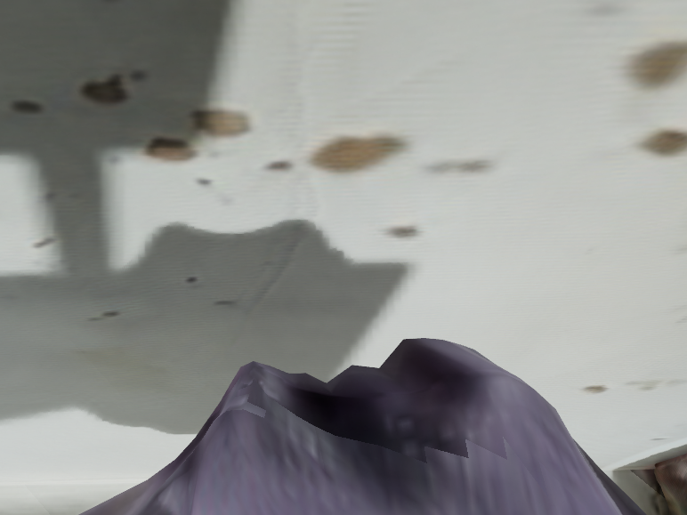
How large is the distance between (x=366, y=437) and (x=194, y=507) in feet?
0.06

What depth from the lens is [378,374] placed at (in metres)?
0.08

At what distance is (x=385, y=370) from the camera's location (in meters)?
0.08

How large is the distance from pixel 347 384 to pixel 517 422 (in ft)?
0.06

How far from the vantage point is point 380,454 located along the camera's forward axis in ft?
0.22

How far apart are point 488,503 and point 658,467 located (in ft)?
1.52

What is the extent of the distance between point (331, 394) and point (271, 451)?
0.01 meters

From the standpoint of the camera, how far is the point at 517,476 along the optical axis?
2.44 inches

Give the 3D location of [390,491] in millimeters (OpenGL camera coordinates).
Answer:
(4, -22, -62)

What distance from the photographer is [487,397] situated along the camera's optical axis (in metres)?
0.07

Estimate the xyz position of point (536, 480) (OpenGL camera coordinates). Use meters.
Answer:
(0.018, -0.021, -0.062)

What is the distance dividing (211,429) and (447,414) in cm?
2.4

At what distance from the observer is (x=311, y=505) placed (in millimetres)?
59

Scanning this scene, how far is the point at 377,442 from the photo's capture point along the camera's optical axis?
0.07 meters

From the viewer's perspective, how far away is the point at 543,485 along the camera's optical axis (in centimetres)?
6.2

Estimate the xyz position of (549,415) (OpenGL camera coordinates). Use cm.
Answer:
(2.1, -1.6, -6.8)

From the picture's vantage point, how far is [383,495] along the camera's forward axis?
0.200 ft
